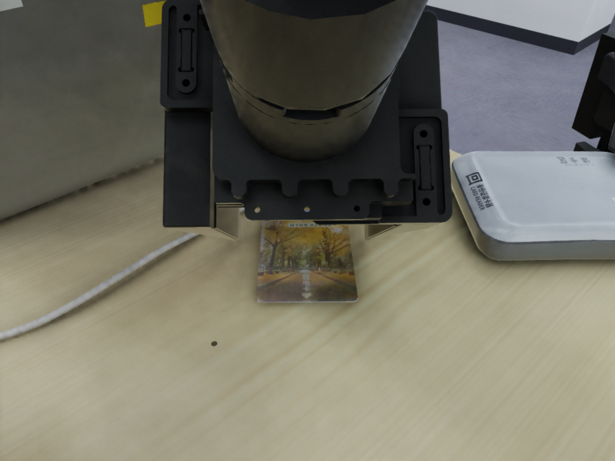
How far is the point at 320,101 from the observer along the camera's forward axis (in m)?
0.126

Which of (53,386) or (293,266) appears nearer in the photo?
(53,386)

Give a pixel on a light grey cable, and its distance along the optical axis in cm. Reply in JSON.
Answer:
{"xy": [41, 322], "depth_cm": 23.6}

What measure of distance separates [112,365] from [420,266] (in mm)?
169

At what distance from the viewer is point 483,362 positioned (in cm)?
22.6

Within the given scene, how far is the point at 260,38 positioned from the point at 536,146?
6.537ft

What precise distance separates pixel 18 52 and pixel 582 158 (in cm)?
33.7

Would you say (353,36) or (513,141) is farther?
(513,141)

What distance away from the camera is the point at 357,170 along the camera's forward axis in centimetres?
18.9

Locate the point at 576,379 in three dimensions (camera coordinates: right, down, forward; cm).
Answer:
(12.3, 6.8, 21.9)

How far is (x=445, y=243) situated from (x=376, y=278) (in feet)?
0.180

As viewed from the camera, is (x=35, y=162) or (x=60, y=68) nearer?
(x=60, y=68)

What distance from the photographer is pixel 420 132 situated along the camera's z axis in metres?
0.213

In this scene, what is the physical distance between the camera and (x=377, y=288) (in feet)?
0.858

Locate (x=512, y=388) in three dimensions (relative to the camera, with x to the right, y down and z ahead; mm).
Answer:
(92, 71, 215)

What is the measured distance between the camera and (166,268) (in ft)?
0.889

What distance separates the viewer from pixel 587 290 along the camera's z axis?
0.262 m

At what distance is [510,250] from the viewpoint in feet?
0.872
